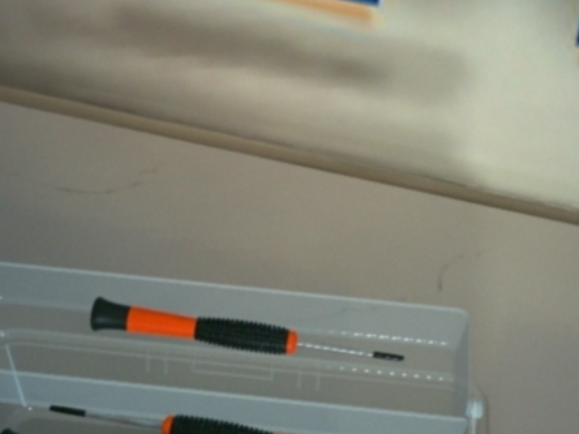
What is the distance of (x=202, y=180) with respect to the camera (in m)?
0.758

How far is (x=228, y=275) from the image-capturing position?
695 mm

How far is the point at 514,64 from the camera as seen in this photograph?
0.686 m

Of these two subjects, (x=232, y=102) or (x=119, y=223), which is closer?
(x=119, y=223)

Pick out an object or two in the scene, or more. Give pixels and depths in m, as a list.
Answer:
- orange black screwdriver (132, 321): 0.504 m

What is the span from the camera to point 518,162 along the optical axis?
738 millimetres

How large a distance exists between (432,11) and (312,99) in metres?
0.116

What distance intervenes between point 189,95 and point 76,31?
91 mm

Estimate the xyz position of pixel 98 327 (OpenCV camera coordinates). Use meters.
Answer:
(-0.088, 0.051, 0.506)

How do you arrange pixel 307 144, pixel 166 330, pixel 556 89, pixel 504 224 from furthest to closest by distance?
pixel 307 144 → pixel 504 224 → pixel 556 89 → pixel 166 330

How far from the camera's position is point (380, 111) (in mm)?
743

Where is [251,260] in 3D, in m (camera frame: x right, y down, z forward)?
(-0.025, 0.028, 0.705)

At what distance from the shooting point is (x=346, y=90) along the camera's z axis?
2.427ft

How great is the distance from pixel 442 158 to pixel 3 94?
13.13 inches

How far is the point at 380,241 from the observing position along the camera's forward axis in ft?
2.361

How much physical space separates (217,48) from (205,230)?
127 mm

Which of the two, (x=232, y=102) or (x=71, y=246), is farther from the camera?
(x=232, y=102)

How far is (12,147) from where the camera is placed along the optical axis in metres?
0.777
